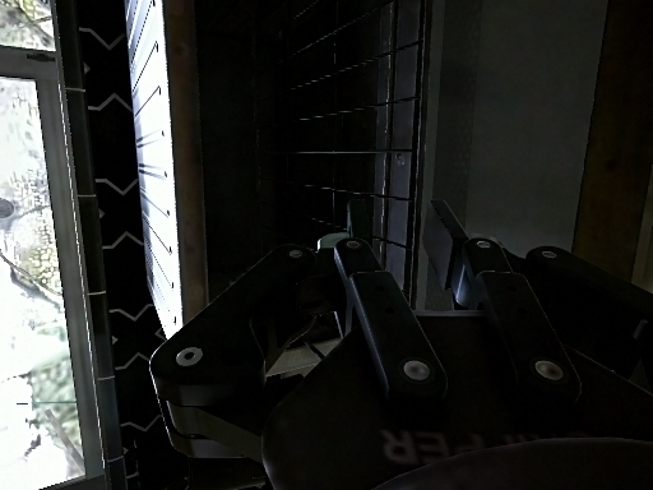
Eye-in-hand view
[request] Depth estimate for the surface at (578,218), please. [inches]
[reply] 8 in
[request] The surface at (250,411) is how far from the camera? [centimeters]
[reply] 8 cm
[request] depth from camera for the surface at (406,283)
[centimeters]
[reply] 35 cm
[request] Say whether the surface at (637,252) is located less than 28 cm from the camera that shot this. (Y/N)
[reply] Y
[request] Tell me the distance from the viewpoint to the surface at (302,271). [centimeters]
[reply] 12 cm
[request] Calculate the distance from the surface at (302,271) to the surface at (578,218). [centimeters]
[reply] 18 cm
